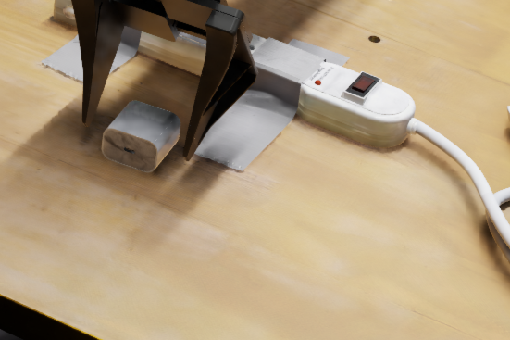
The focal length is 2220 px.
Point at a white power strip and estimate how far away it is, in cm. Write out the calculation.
Pixel: (323, 94)
Endpoints: (300, 83), (416, 128)
Apparent size = √((416 − 300)² + (128 − 83)²) = 124 px
True size ≈ 9.0 cm
Depth = focal length × true size ÷ apparent size = 2220 × 9.0 ÷ 124 = 161.1 cm
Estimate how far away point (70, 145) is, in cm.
156.4
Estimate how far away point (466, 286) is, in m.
1.50
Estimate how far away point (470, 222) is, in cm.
156.2
